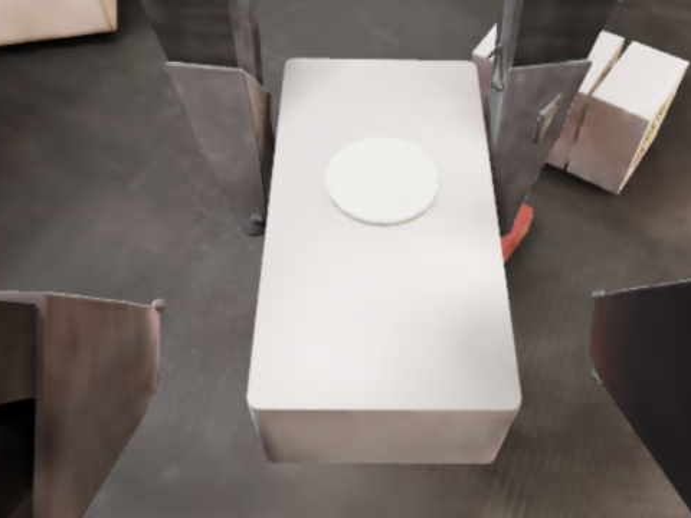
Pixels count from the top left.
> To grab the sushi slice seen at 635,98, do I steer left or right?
right
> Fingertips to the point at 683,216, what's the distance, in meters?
0.188 meters
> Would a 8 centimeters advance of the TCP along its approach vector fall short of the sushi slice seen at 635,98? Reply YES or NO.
YES
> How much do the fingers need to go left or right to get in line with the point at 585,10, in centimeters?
3.2 centimeters right
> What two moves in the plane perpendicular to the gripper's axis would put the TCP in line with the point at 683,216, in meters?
0.110 meters right; 0.021 meters down
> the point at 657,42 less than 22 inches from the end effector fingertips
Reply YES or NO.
YES
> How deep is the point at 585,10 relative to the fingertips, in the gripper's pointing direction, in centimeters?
2.3 centimeters
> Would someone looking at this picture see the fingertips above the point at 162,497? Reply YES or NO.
YES
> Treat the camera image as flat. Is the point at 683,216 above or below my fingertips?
above
